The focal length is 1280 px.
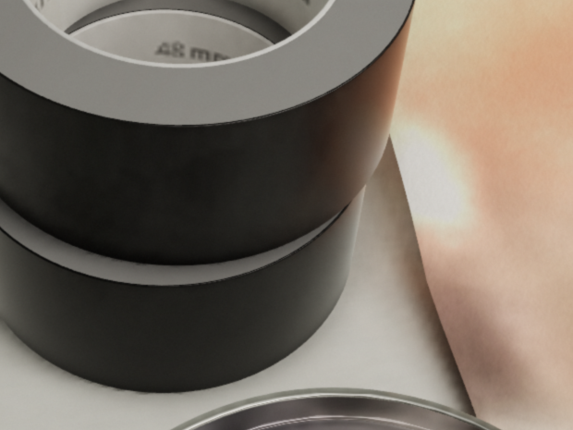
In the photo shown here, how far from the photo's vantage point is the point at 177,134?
266 mm

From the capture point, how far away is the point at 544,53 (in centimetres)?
36.3

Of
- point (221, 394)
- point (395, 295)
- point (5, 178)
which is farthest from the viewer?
point (395, 295)

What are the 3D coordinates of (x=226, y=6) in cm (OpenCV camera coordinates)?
(-1.7, -5.8, 35.8)

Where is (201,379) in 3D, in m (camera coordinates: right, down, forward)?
(-0.022, 0.043, 0.335)

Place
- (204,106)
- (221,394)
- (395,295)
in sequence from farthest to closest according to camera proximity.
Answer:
(395,295), (221,394), (204,106)

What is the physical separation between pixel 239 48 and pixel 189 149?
0.10 metres

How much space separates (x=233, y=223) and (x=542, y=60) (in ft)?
0.39

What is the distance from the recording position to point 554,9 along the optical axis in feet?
1.21

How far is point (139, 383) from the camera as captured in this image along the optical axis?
0.33m

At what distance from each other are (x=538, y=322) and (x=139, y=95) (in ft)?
0.44

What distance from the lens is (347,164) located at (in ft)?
0.99

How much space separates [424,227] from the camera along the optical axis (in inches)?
13.96

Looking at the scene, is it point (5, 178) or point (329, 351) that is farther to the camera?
point (329, 351)

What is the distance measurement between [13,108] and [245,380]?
107mm

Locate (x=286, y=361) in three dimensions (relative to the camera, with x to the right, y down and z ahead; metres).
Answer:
(0.000, 0.040, 0.348)

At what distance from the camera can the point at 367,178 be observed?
1.050 ft

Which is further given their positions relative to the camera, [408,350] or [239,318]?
[408,350]

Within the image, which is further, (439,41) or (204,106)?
(439,41)

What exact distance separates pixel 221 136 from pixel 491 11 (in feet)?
0.44

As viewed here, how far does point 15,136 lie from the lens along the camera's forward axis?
28.3cm

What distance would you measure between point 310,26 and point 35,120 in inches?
2.50

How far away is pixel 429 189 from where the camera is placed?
0.36 meters
